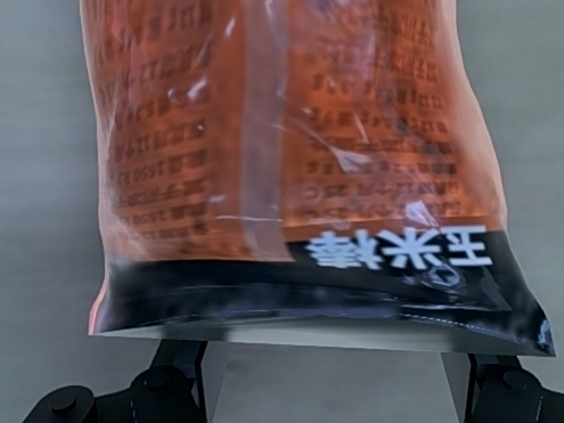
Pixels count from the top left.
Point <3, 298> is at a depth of 20.9 centimeters.
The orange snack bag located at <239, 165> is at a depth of 10.8 centimeters.
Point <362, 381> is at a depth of 21.7 centimeters.
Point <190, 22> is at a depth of 9.9 centimeters.
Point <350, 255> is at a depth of 11.2 centimeters.
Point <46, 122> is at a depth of 18.0 centimeters.
